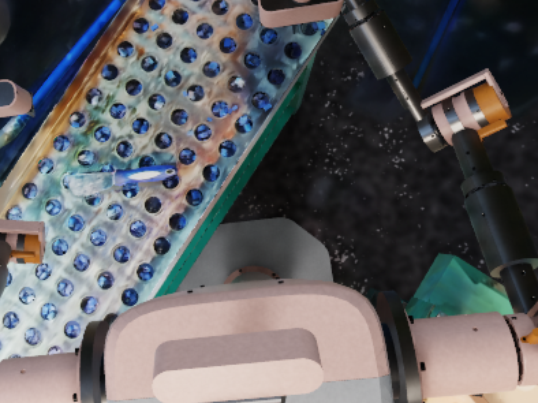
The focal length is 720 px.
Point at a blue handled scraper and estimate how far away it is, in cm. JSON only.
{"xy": [97, 182], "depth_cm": 140.7}
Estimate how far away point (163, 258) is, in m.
1.379
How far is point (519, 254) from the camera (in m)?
0.947
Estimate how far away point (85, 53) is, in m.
2.326
